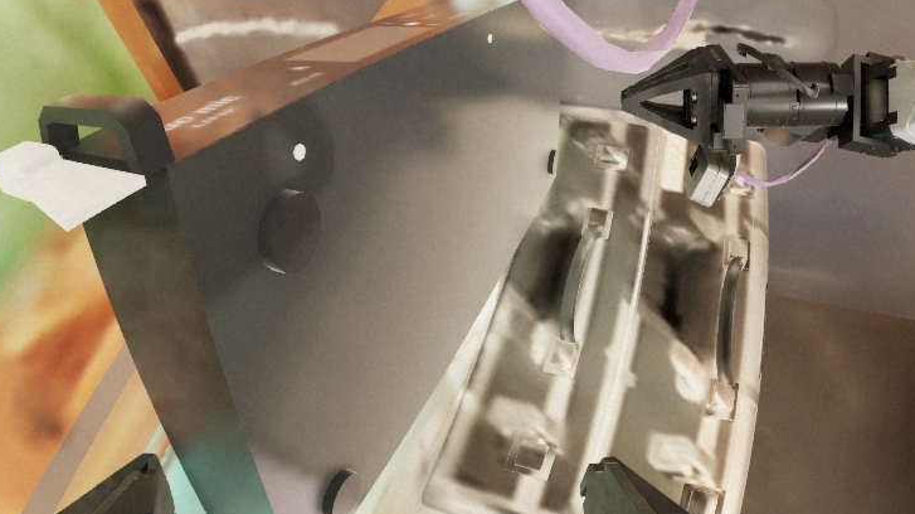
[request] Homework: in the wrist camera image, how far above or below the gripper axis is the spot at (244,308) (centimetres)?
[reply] up: 1.6
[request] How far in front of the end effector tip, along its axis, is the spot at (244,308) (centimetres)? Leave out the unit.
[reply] 4.2
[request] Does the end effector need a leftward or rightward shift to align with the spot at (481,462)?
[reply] right
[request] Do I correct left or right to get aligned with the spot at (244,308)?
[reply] left
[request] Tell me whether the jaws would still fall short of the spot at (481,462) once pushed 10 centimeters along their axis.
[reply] yes
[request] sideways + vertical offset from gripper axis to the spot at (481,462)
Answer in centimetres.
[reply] right: 8.6, down: 29.6
